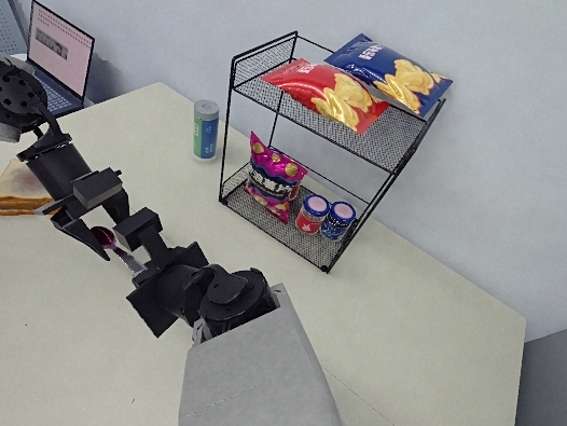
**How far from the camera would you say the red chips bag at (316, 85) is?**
I'd estimate 45.5 centimetres.

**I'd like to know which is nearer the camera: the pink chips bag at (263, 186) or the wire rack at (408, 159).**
It looks like the wire rack is nearer.

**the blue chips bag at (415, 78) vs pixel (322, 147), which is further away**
Pixel (322, 147) is the farther one.

